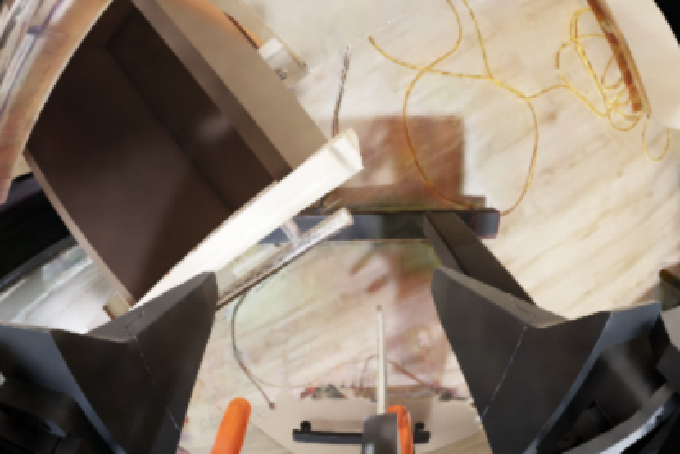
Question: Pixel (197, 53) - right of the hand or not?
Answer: no

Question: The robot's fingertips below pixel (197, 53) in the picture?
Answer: yes

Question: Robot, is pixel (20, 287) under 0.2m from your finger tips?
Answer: no

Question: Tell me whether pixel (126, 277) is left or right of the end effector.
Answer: left

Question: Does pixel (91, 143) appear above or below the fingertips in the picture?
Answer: above

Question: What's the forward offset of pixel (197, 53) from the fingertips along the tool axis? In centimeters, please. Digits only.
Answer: 8.7

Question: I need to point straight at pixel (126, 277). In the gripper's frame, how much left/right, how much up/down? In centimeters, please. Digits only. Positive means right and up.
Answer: -16.1, -5.7

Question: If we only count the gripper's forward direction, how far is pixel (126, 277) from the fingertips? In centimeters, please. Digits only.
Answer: 11.0

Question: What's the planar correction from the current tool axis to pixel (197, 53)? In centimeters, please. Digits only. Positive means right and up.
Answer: -6.9, 10.2

